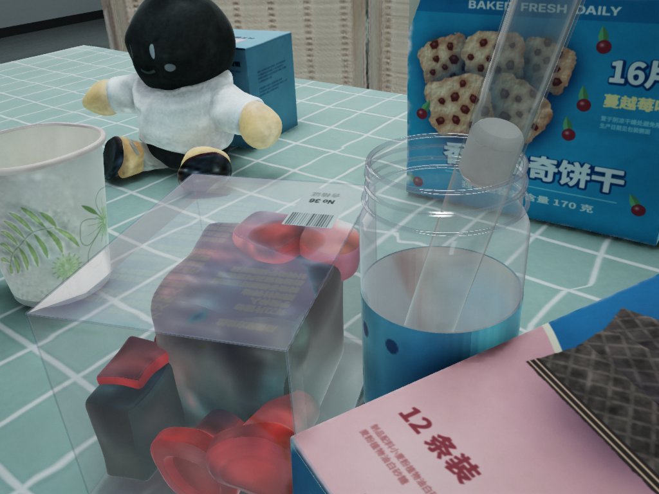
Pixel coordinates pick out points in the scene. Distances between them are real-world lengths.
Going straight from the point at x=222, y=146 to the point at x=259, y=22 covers 29 in.
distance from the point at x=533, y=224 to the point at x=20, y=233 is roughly 12 in
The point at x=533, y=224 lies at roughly 16 in from the camera.
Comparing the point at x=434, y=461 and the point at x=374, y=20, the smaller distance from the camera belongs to the point at x=434, y=461.
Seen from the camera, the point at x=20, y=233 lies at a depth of 12 in.
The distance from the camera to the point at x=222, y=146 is 19 in.
